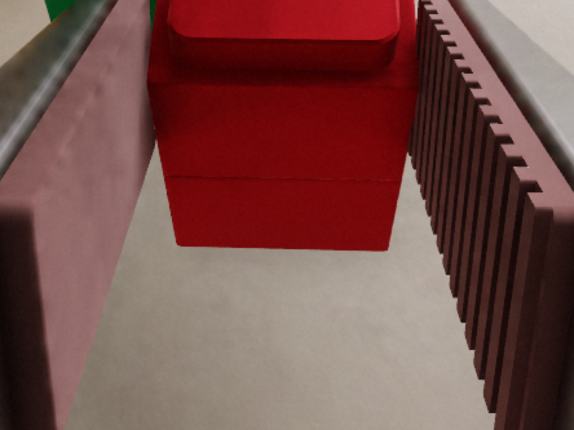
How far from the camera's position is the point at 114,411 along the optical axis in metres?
0.16

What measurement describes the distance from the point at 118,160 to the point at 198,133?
0.03 meters

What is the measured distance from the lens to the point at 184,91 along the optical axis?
0.11 meters

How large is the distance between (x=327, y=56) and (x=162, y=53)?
0.02 m

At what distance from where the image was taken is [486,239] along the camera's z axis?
7.3cm

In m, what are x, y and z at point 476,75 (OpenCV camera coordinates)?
(0.017, -0.012, 0.082)

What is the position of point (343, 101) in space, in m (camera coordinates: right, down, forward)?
(0.007, -0.013, 0.108)

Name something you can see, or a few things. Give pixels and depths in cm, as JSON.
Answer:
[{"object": "red cube", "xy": [325, 133], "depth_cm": 11.4}]

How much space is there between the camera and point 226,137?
0.377ft

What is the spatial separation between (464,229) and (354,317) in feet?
0.29

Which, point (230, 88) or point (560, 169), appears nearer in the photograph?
point (560, 169)

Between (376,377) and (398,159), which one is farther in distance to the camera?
(376,377)

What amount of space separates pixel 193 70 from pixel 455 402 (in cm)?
8.4

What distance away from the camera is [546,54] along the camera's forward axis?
0.277 feet

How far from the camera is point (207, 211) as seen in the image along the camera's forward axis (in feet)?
0.43

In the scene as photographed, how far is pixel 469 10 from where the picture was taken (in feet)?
0.32

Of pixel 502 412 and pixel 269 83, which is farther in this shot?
pixel 269 83

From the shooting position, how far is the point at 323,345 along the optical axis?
16.7cm
